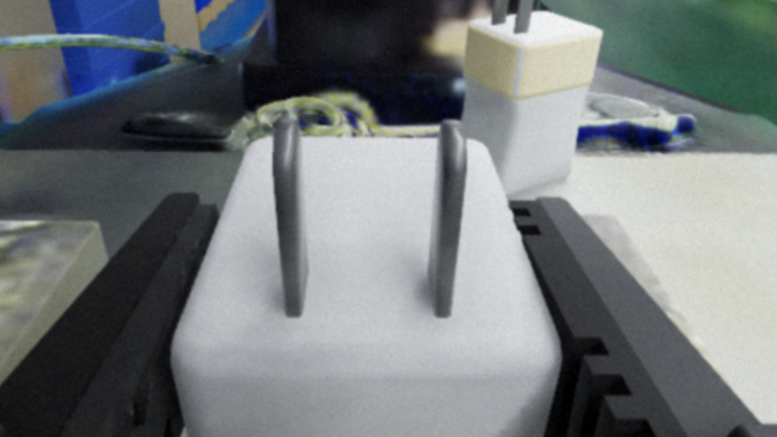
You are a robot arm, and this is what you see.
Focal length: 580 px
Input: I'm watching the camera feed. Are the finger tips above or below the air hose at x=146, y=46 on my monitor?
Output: Below.
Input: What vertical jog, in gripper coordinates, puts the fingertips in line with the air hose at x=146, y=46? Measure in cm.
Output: 3 cm down.
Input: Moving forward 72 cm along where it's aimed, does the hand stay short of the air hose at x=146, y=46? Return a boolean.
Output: False
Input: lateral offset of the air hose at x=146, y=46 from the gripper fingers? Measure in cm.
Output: 13 cm to the left.
